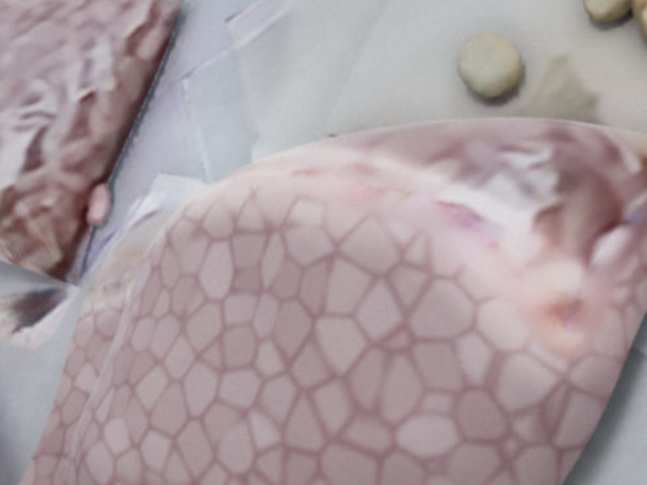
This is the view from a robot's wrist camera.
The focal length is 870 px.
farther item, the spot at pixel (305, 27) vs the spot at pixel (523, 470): the spot at pixel (305, 27)
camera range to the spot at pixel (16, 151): 37 cm
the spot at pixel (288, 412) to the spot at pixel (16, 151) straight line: 22 cm
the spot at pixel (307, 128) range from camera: 28 cm
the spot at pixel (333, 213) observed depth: 21 cm
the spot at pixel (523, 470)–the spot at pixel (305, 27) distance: 17 cm
